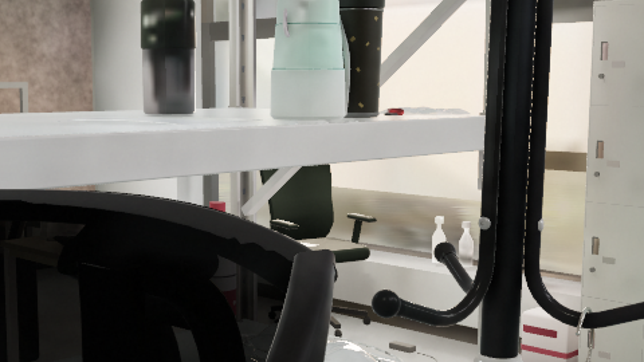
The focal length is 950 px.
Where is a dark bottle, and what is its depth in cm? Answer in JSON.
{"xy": [169, 95], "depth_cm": 144.4}
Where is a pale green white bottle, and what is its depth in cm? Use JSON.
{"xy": [298, 46], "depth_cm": 122.8}
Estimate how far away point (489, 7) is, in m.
1.44
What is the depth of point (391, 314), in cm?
71.0
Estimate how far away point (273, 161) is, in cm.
111.9
